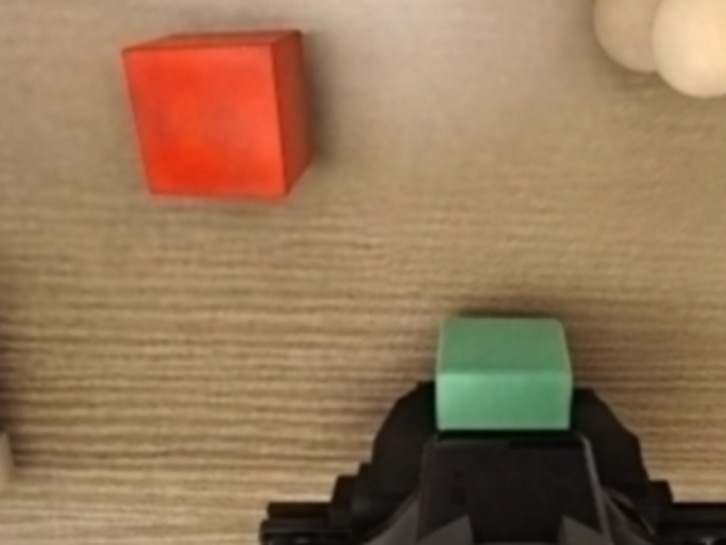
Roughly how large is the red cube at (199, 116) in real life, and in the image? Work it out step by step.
True size ≈ 3.7 cm
Edge pixels: (134, 121), (307, 110)
Size in pixels = √((307 − 134)² + (121 − 110)²) = 173 px
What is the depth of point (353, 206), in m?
0.199
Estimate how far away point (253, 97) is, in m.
0.159
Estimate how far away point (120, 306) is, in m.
0.211
